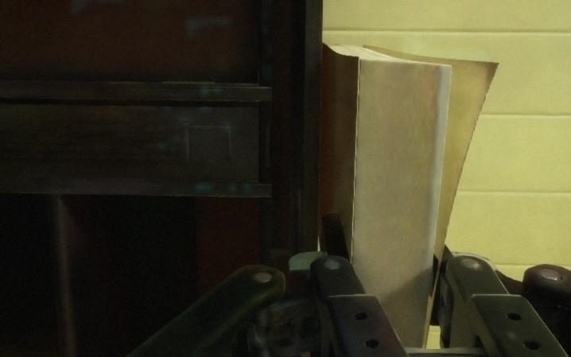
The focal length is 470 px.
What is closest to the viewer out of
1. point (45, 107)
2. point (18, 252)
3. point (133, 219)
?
point (45, 107)

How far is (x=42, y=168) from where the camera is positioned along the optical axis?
217 millimetres

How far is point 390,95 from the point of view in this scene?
0.118 metres

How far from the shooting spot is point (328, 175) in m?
0.216

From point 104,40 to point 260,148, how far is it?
85 mm

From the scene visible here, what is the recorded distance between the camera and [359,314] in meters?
0.096

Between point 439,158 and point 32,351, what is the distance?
0.281 meters

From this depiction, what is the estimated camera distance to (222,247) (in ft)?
1.587

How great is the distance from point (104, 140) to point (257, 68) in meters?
0.075

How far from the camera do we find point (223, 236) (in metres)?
0.481

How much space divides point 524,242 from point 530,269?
17.15 inches

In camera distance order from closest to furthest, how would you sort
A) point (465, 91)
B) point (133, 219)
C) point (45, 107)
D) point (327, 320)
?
point (327, 320) → point (465, 91) → point (45, 107) → point (133, 219)

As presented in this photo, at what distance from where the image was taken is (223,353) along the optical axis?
101mm

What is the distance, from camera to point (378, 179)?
124 millimetres

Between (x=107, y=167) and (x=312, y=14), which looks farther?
(x=107, y=167)

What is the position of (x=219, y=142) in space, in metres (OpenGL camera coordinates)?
(-0.029, 0.016, -0.207)

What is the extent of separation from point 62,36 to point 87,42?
1.1 cm

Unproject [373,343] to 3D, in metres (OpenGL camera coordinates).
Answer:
(0.016, -0.031, -0.088)

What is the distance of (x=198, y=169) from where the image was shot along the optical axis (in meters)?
0.213

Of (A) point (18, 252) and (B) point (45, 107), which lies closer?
(B) point (45, 107)

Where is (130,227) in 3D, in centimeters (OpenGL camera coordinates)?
(-10.0, -3.1, -30.4)
